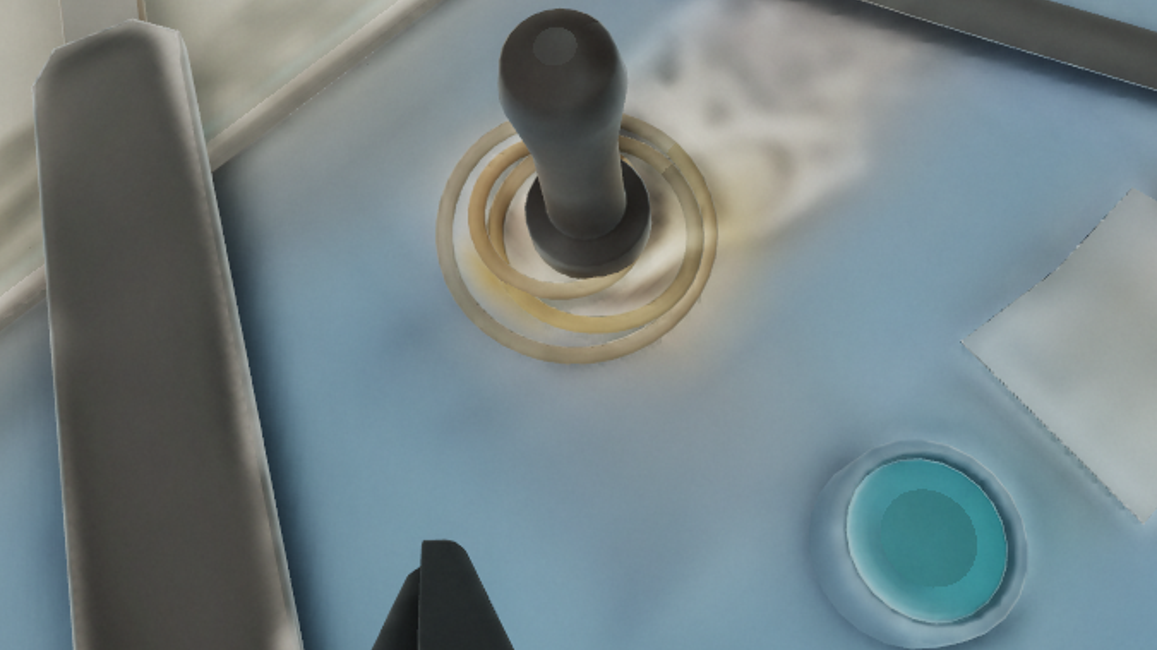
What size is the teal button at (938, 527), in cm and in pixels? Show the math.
Actual size: about 2.3 cm
Edges: (873, 593), (979, 487)
Size in pixels = sqrt((979 - 873)^2 + (593 - 487)^2) = 150 px
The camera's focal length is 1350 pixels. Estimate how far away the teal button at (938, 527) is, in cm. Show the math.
Depth = focal length * actual size / size in pixels = 1350 * 2.3 / 150 = 20.7 cm
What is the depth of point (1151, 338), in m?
0.216
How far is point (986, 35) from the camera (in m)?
0.233
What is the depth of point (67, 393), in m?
0.200
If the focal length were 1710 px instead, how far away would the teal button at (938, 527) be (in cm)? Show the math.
Depth = focal length * actual size / size in pixels = 1710 * 2.3 / 150 = 26.2 cm
